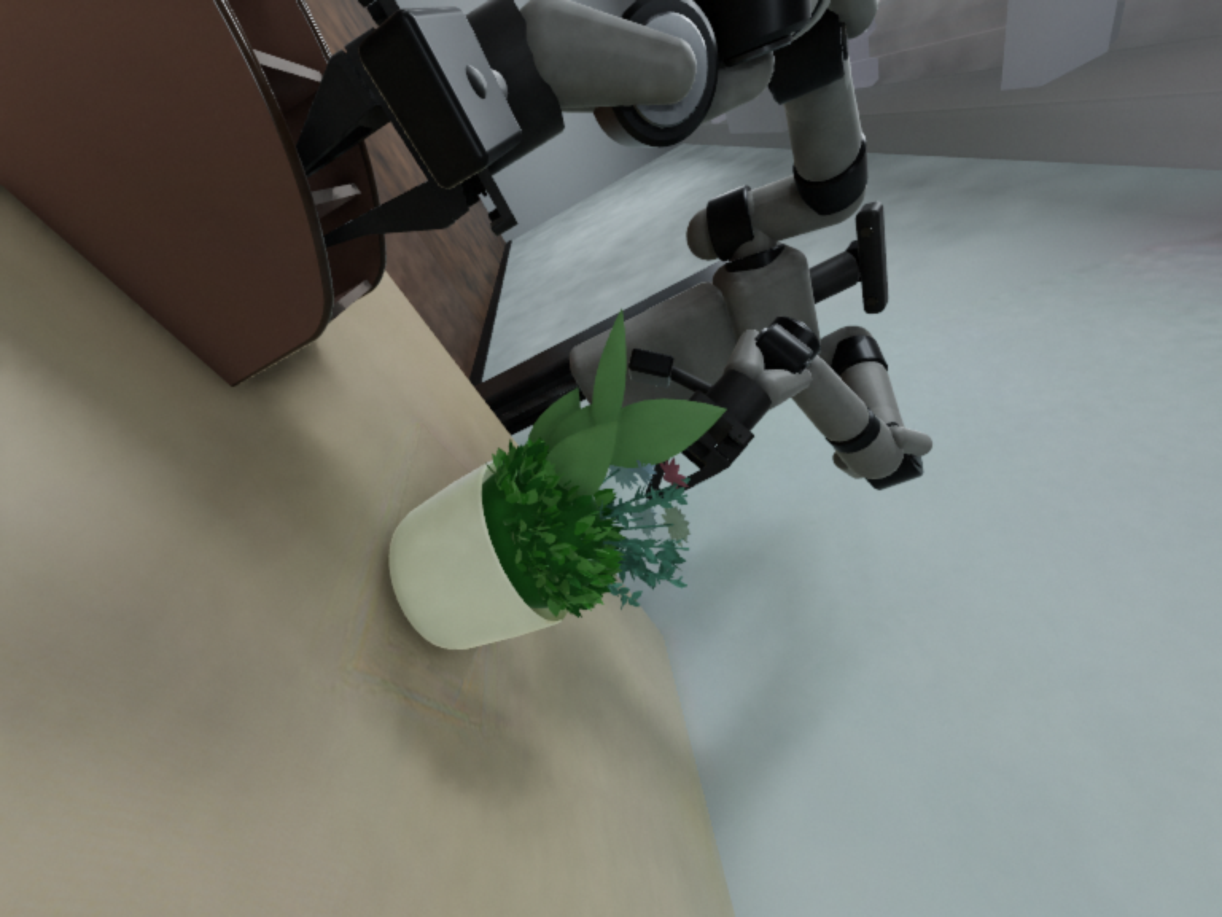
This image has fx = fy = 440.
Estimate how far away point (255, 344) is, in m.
0.22
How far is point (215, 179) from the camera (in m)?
0.18
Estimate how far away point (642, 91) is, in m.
0.20
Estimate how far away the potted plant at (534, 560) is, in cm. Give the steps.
Real size ≈ 22.8 cm
Endpoints: (445, 647), (700, 402)
Apparent size = √((700 − 445)² + (647 − 402)²) = 354 px
Depth = focal length × real size / apparent size = 440 × 22.8 / 354 = 28.3 cm
